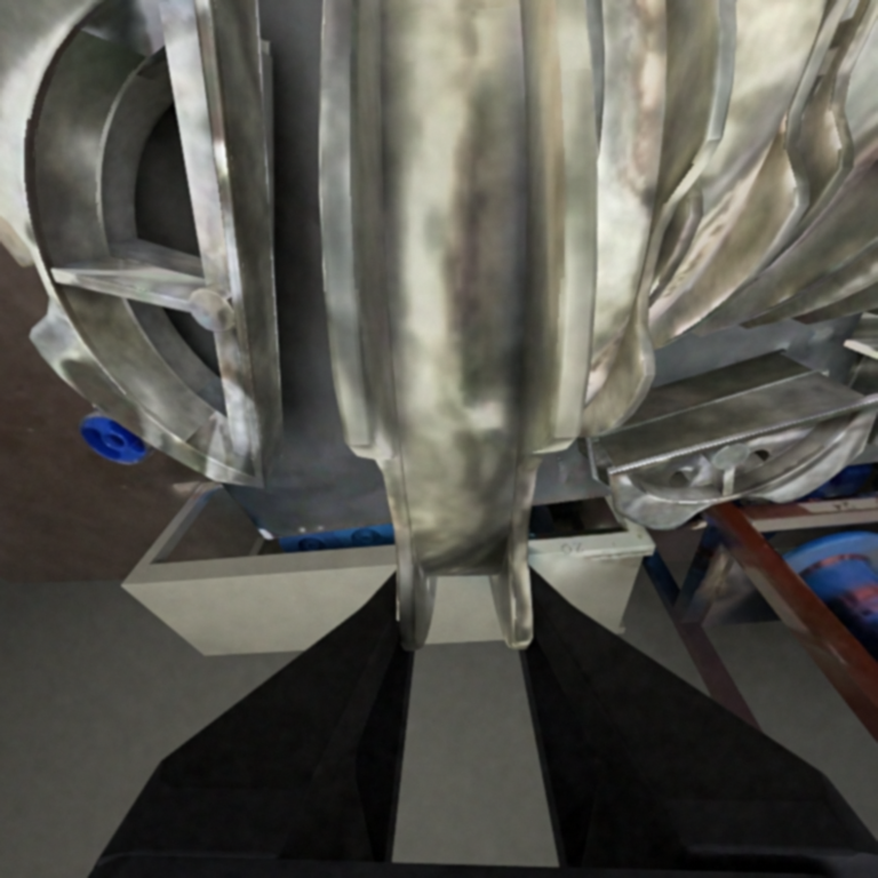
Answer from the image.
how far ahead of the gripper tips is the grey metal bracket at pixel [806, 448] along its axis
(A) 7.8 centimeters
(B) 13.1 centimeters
(A)
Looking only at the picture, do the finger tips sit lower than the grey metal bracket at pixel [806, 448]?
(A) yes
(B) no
(A)
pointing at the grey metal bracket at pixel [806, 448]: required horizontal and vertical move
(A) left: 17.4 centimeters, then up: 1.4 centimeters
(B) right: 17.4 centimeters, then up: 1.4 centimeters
(B)
